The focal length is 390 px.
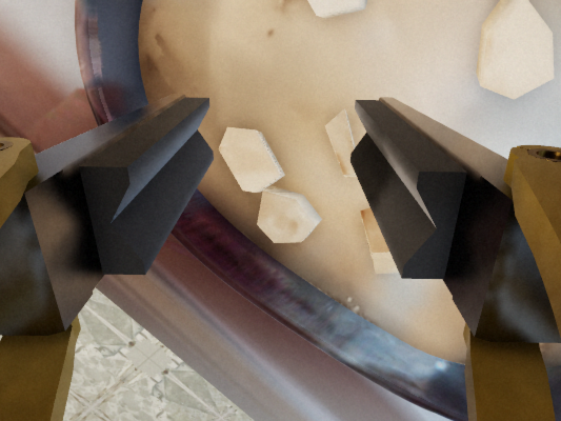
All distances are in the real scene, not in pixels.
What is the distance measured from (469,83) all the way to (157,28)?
0.172m

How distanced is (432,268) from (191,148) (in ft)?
0.245

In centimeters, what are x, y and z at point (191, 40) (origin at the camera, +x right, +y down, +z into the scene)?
(-4.8, -9.2, 21.2)

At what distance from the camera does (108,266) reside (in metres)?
0.069

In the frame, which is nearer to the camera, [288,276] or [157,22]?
[157,22]

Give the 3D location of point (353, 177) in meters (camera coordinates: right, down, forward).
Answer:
(0.043, -0.019, 0.230)

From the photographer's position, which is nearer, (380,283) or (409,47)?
(409,47)

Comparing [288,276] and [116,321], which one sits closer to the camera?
[288,276]

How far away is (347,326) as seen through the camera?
24.3 cm

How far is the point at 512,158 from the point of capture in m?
0.050

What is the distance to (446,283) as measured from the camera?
6.7 centimetres

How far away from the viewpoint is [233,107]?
222 mm

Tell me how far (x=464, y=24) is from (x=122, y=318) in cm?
141.8

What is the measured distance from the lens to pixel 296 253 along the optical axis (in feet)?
0.813

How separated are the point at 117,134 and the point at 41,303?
1.37 inches

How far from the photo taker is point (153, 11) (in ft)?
0.684

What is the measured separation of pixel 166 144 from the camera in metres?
0.081
